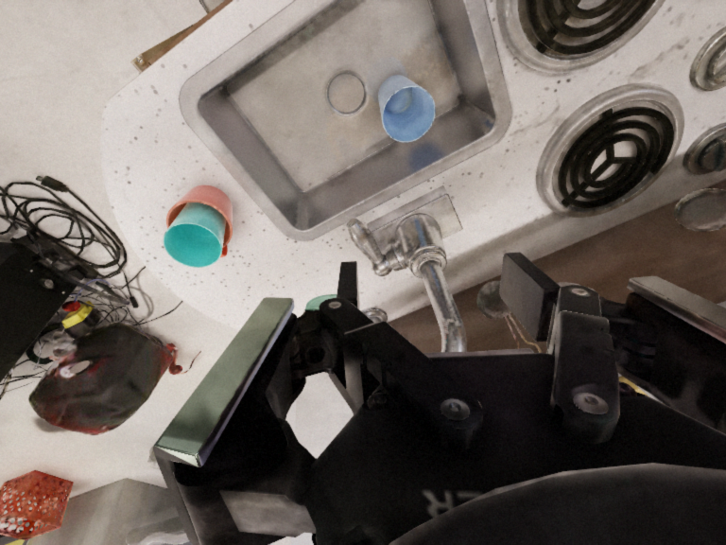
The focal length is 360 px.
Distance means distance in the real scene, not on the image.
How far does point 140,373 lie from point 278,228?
1.02 meters

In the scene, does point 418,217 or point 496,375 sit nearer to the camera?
point 496,375

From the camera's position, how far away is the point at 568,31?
0.931ft

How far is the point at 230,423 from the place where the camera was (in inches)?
3.05

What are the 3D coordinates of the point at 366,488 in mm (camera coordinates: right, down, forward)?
(0, 37, 62)

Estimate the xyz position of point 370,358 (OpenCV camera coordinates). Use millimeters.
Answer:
(1, 21, 88)

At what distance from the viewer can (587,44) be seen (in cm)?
29.2

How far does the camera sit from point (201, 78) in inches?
11.35

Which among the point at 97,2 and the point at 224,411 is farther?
the point at 97,2

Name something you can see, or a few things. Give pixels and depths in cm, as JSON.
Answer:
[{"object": "hob knob", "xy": [722, 60], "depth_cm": 31.7}, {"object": "blue cup", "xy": [395, 103], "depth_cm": 38.2}, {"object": "faucet", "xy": [458, 342], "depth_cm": 27.7}, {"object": "black bag", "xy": [69, 390], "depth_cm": 101.0}, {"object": "hanging utensil", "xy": [702, 208], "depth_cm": 34.4}]

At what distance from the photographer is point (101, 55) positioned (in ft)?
2.38

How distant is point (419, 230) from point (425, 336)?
0.17 m

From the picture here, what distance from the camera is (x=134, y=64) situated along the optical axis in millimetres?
286

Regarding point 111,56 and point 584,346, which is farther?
point 111,56

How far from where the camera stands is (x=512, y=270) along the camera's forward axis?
15.0 centimetres

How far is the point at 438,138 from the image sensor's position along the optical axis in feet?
1.24

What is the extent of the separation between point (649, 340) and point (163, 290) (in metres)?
1.28

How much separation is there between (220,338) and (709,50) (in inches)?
54.25
